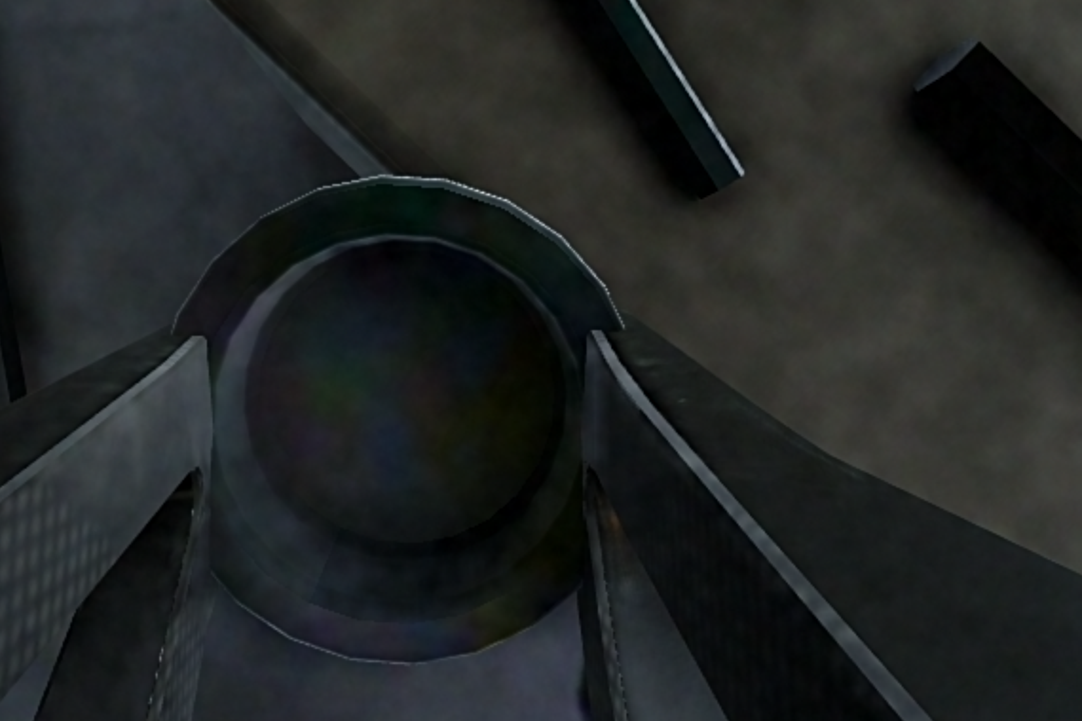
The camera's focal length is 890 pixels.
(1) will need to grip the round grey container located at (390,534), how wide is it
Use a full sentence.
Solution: The real-world width of the round grey container located at (390,534) is close to 3.3cm.
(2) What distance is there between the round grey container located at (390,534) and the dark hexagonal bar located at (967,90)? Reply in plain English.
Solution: Straight-line distance, the round grey container located at (390,534) to the dark hexagonal bar located at (967,90): 10.5cm.
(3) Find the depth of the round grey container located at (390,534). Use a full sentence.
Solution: The camera is separated from the round grey container located at (390,534) by 8.5cm.
